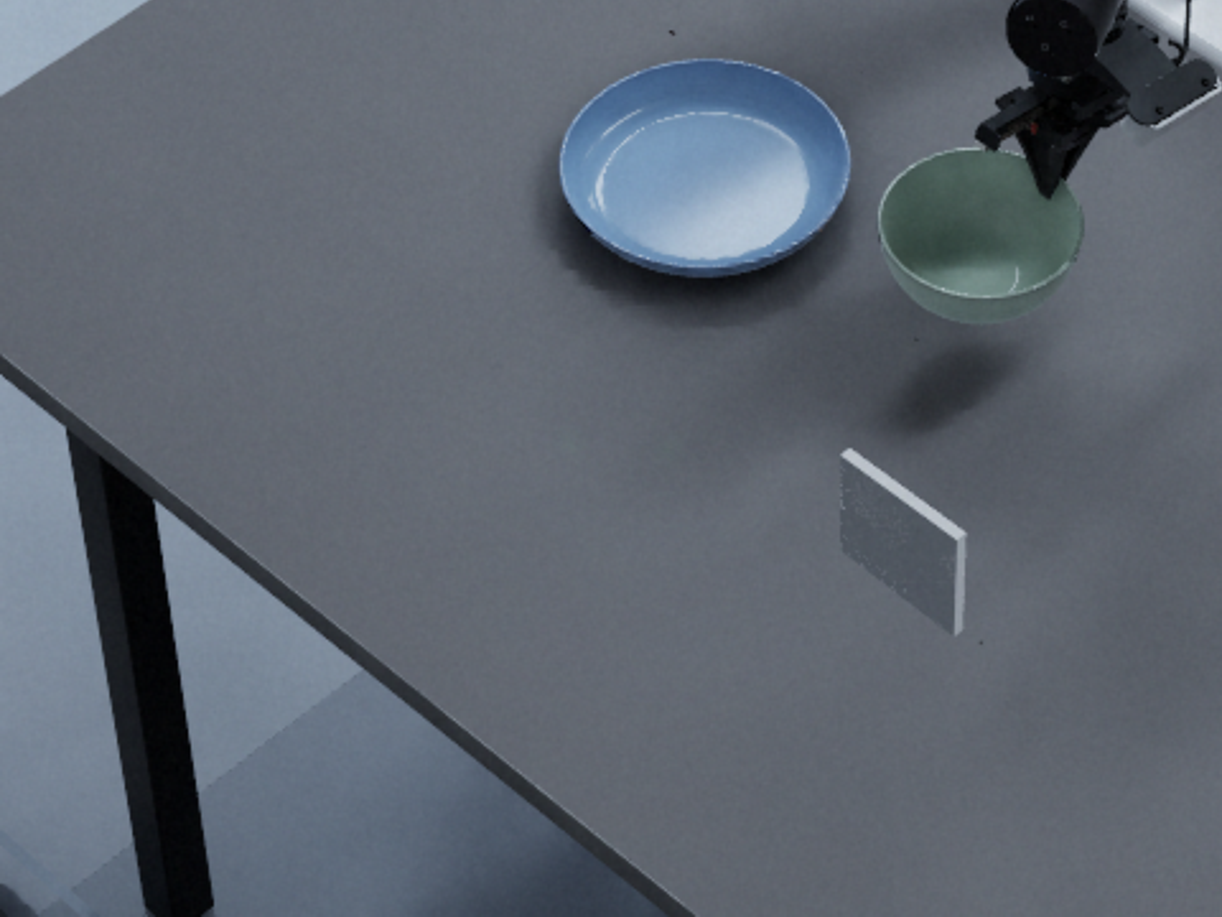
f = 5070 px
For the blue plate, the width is 0.6 feet.
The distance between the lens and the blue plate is 11.3 feet.
